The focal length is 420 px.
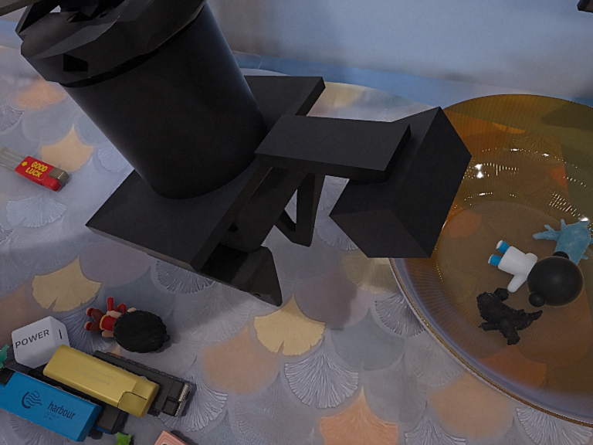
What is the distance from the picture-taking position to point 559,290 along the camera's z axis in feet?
1.048

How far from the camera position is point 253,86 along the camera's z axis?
199mm

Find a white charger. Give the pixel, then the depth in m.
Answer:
(49, 331), 0.308 m

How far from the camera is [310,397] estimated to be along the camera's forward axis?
314 millimetres

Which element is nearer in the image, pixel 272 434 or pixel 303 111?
pixel 303 111

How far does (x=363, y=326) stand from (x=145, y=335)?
0.558 feet

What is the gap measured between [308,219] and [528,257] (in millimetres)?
221

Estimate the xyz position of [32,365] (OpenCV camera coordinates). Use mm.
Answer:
(-198, 108, 313)

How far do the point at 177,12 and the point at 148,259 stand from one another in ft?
0.952

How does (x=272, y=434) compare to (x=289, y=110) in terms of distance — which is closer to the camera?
(x=289, y=110)

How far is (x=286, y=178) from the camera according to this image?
0.599ft

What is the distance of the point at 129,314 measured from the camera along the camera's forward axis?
31.8 centimetres

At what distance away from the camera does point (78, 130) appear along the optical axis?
0.423 metres

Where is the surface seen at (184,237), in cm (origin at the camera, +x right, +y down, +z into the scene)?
(-4.0, 0.5, 15.0)

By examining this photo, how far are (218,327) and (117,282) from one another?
98 mm

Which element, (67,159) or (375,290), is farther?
(67,159)

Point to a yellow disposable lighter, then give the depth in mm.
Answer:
(119,393), 291 mm

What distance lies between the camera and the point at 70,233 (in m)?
0.381

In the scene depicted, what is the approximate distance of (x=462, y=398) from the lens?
31.3 centimetres
